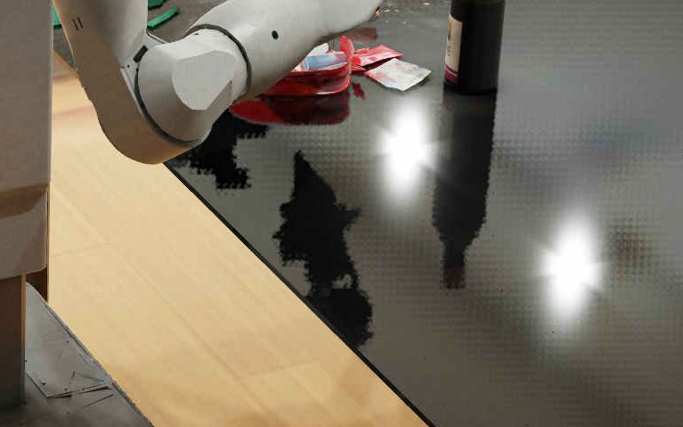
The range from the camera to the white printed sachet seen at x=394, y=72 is 12 ft.
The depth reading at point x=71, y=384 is 12 ft.
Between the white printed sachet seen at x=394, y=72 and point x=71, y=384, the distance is 2 ft.
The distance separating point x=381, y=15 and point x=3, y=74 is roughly 2 ft.
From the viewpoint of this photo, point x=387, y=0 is 13 ft away.
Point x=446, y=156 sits 11 ft from the camera.
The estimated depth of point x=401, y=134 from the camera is 11 ft.
